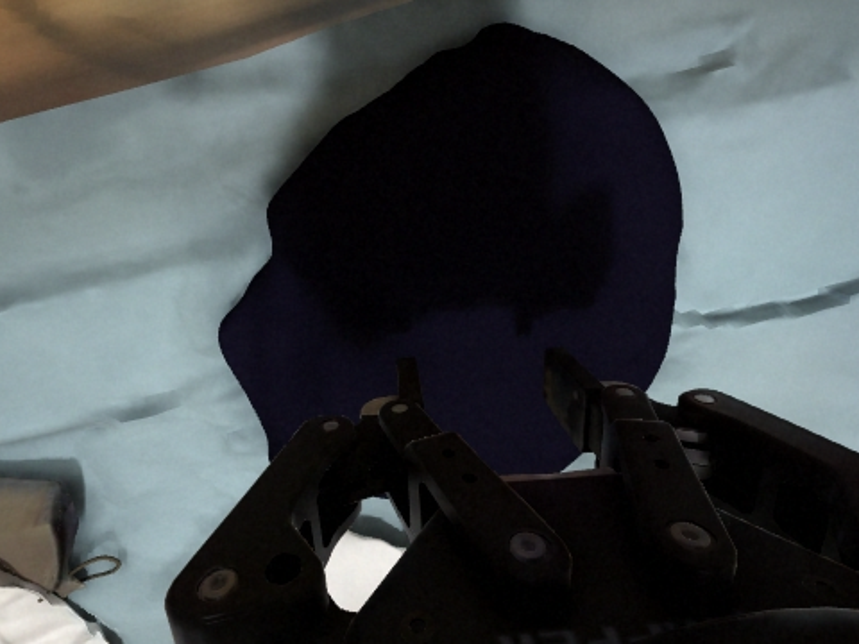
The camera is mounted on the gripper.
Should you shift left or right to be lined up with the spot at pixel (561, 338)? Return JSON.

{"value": "right"}

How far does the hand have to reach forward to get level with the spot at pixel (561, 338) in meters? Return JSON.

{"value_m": 0.034}

